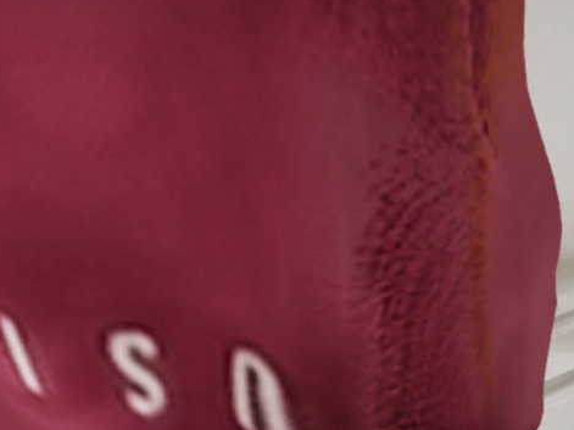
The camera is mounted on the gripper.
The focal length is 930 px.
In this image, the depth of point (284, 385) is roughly 0.092 m.
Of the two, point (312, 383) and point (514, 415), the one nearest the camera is point (312, 383).
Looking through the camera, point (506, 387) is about 0.112 m away.
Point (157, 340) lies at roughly 0.096 m from the camera.
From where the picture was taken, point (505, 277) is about 0.105 m away.
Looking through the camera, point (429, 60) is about 0.086 m away.
